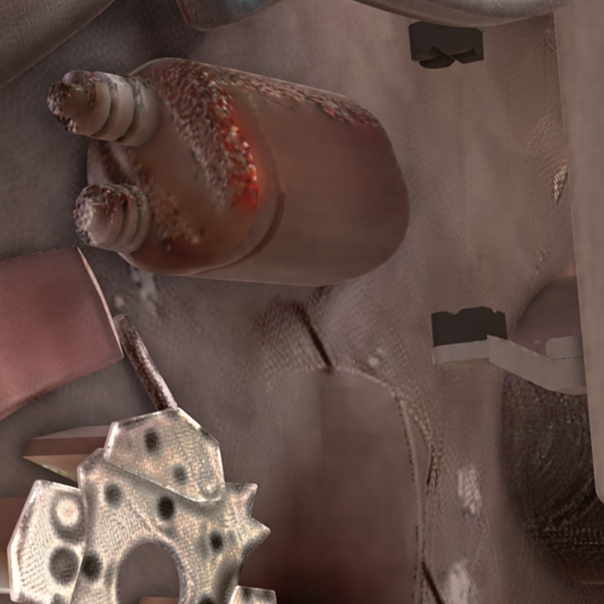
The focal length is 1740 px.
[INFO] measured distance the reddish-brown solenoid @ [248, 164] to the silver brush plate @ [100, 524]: 10.2 cm.
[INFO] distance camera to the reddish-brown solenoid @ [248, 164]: 45.8 cm.
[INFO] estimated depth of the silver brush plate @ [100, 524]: 43.1 cm.
